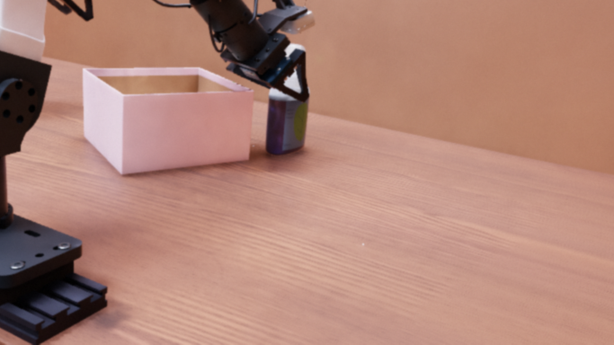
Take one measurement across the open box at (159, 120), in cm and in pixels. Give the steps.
Real size ≈ 24.7 cm
Edges: (83, 121), (251, 119)
Size in pixels = √((251 - 83)² + (121 - 119)²) = 168 px
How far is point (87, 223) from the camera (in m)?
0.586
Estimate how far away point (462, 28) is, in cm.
102.2
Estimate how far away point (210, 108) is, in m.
0.774
